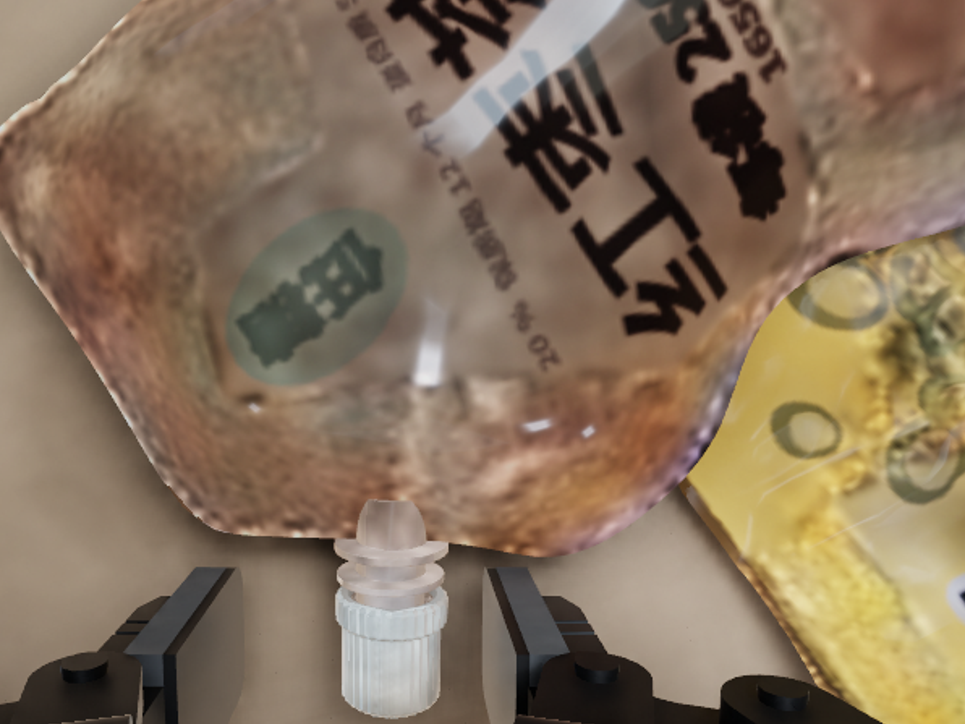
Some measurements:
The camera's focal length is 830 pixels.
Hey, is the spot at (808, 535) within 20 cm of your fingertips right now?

Yes.

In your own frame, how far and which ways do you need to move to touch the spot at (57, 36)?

Left: 5 cm, up: 10 cm, forward: 2 cm.

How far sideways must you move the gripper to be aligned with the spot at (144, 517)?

Left: 4 cm.

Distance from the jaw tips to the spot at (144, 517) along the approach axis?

About 2 cm.

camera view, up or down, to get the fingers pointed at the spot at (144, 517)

Up.

